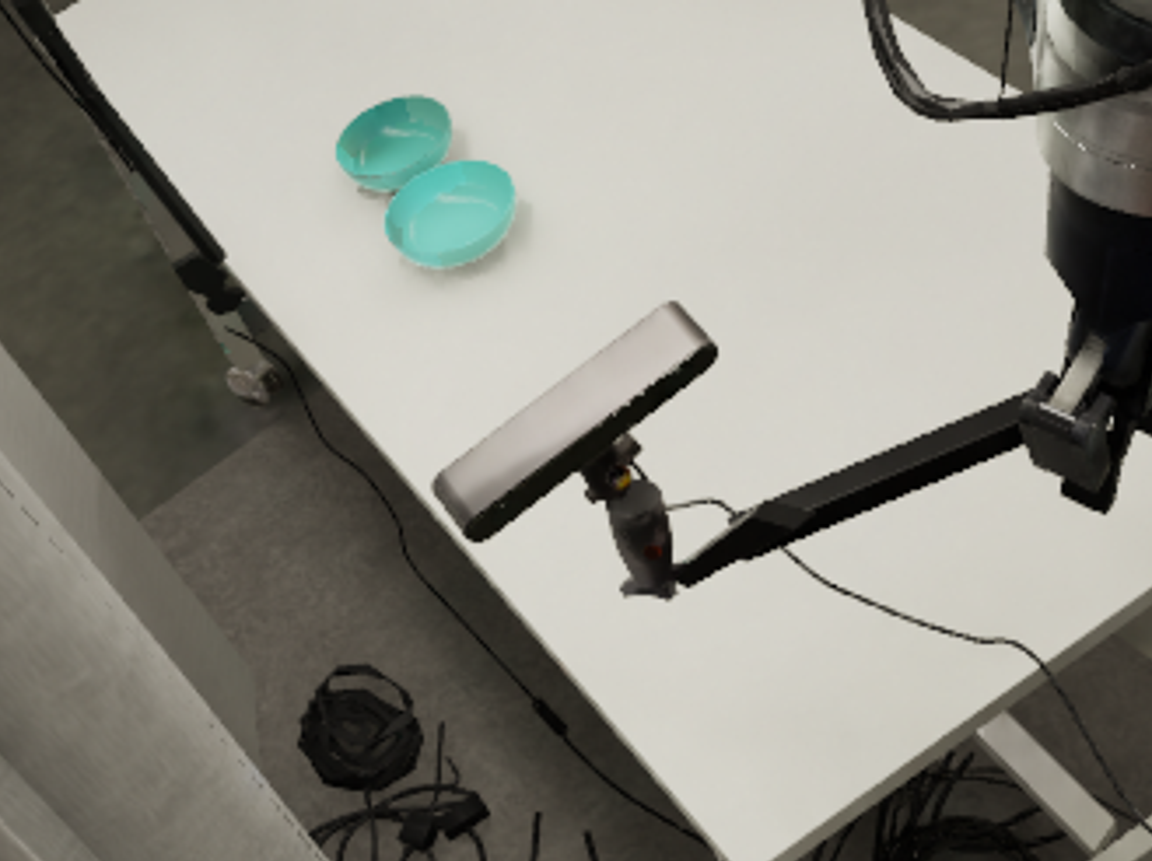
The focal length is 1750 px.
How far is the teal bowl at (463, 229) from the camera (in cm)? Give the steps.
Physical size ≈ 15.0 cm
Edge pixels: (392, 244), (514, 183)
Size in pixels = sqrt((514 - 392)^2 + (244 - 183)^2) = 136 px
Distance from the camera = focal length * physical size / size in pixels = 1750 * 15.0 / 136 = 193.0 cm
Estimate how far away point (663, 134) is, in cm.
194.3
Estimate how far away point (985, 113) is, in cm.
54.1
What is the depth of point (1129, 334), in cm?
61.8
